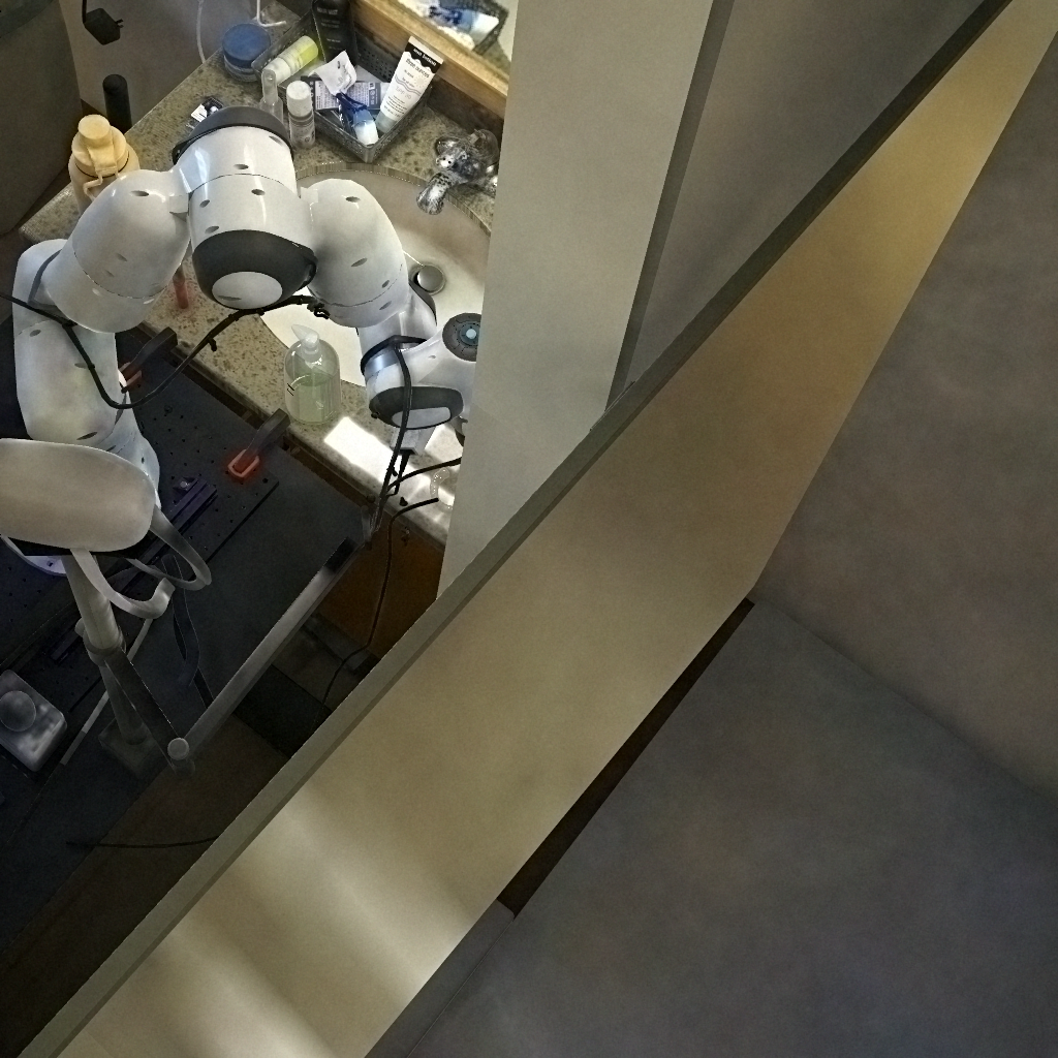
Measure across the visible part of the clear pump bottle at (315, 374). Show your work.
Actual span: about 7.3 cm
Edge pixels: (284, 374), (339, 374)
Span in pixels = 339 - 284 = 55 px
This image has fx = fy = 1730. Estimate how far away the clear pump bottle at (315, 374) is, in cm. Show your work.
Distance from the camera = focal length * actual span / span in pixels = 1730 * 7.3 / 55 = 229.6 cm
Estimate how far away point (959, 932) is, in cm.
294.8
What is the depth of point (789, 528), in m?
2.916
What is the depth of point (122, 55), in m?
3.187
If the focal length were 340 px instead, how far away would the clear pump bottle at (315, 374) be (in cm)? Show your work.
Distance from the camera = focal length * actual span / span in pixels = 340 * 7.3 / 55 = 45.1 cm
